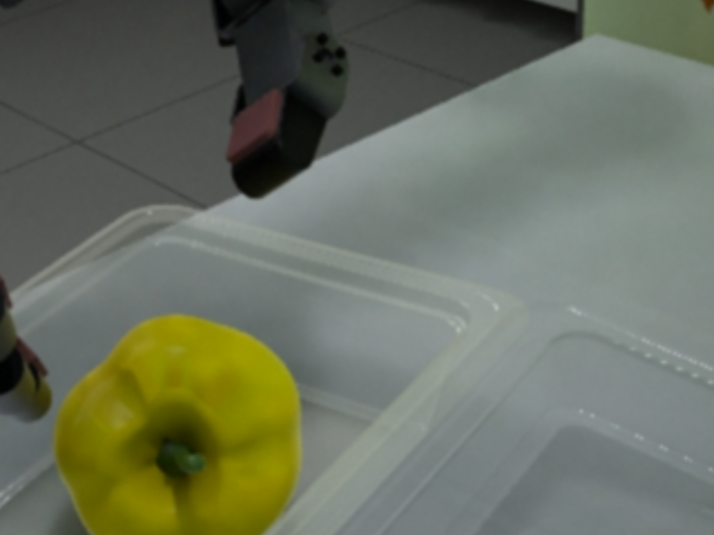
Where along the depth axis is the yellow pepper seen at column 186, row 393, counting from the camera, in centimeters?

43.5 centimeters

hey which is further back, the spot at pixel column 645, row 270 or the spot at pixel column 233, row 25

the spot at pixel column 645, row 270

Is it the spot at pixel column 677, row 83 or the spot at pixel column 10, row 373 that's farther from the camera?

the spot at pixel column 677, row 83

